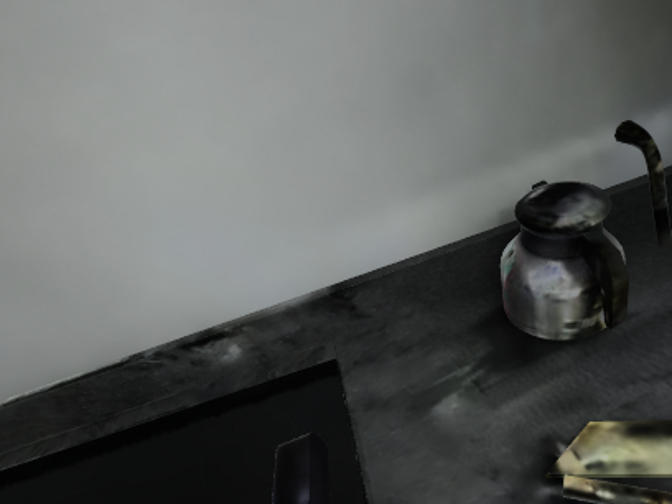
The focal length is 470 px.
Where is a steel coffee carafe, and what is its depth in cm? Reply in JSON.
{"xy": [544, 284], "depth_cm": 62.3}
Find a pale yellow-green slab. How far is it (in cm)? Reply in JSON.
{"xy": [600, 438], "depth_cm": 54.7}
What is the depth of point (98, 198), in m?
0.609
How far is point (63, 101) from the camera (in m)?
0.531
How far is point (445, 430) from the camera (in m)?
0.628
